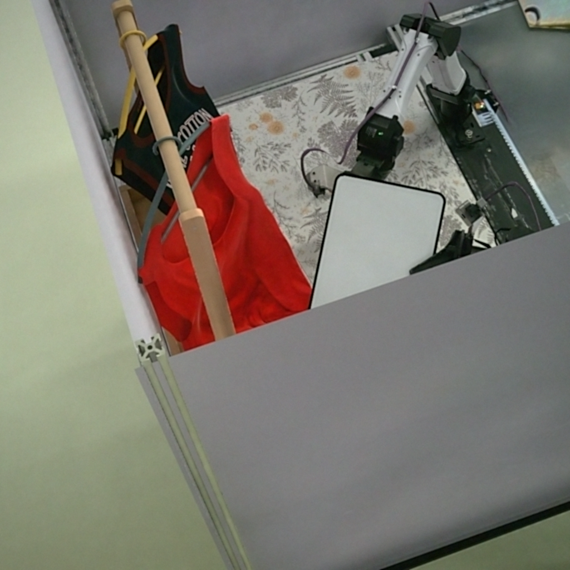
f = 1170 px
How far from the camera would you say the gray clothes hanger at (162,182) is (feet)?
6.7 feet
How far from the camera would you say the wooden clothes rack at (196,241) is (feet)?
6.4 feet
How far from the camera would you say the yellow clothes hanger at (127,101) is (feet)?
7.1 feet
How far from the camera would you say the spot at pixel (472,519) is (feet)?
7.1 feet
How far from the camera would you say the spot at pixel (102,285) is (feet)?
11.4 feet
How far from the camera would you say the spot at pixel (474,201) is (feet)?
8.4 feet
